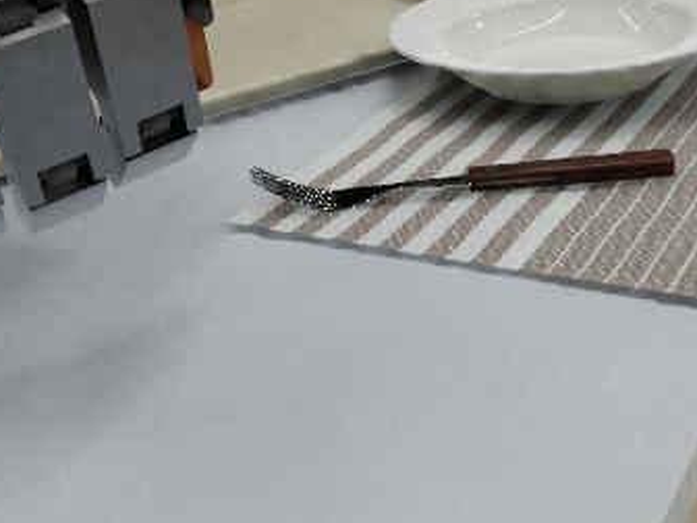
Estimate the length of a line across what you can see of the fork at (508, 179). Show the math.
Real size ≈ 19.5 cm
Endpoints: (265, 190), (673, 172)
Size in pixels = √((673 - 265)² + (190 - 172)²) = 408 px
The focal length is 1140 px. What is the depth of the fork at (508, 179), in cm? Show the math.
Depth = focal length · real size / size in pixels = 1140 · 19.5 / 408 = 54.5 cm
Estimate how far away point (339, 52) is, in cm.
78.1
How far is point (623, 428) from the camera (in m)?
0.375
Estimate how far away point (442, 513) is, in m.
0.345
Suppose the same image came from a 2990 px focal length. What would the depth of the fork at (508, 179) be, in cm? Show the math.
Depth = focal length · real size / size in pixels = 2990 · 19.5 / 408 = 142.9 cm
